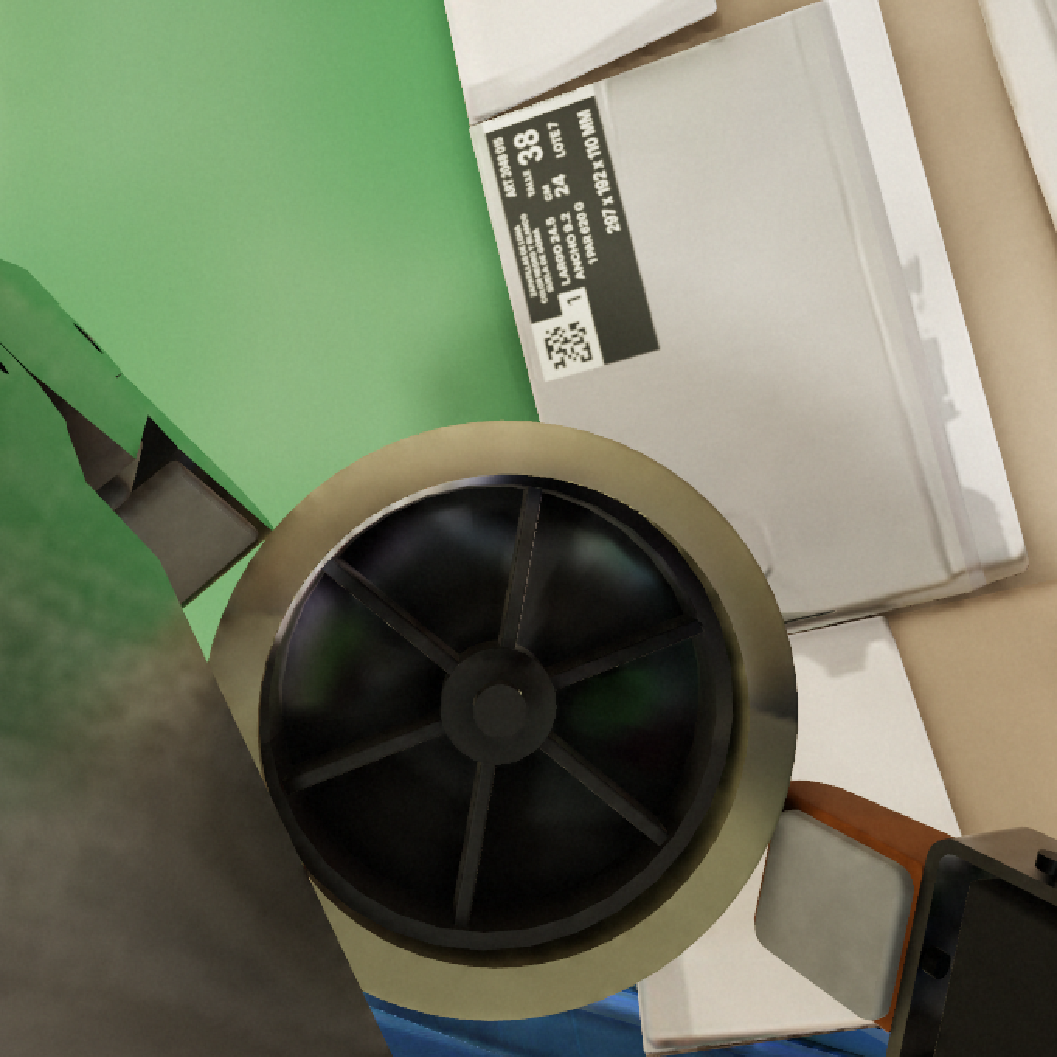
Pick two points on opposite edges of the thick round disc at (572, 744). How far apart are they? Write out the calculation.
Physical size ≈ 9.0 cm
Endpoints: (425, 431), (673, 959)
Apparent size = √((673 - 425)² + (959 - 431)²) = 583 px
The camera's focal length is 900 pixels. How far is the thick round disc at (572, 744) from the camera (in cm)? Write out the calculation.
Distance from the camera = focal length · physical size / apparent size = 900 · 9.0 / 583 = 13.9 cm
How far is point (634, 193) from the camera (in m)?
0.297
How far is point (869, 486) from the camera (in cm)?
28.4
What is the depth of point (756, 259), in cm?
29.0
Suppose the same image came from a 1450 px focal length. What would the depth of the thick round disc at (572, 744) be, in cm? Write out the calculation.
Distance from the camera = focal length · physical size / apparent size = 1450 · 9.0 / 583 = 22.4 cm
